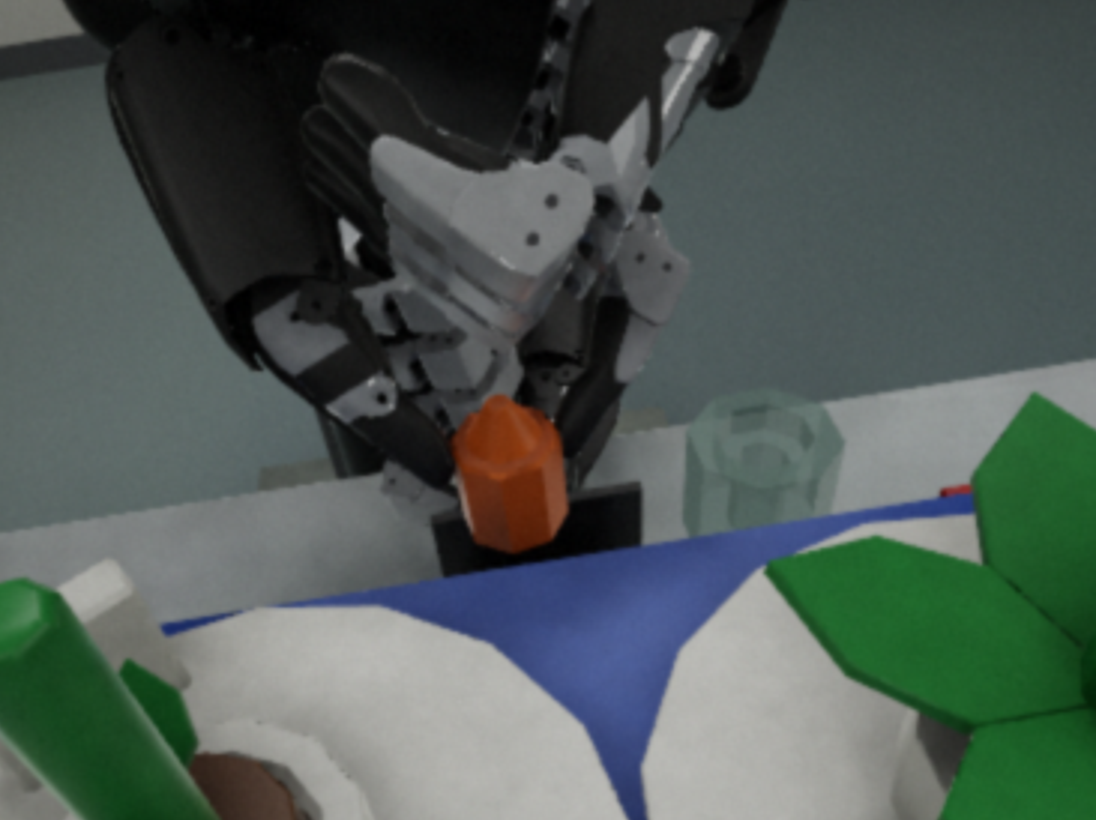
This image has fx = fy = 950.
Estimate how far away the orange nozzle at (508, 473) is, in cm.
20.6
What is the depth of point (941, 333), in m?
1.57
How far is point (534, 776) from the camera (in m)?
0.13
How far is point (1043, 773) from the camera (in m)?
0.09
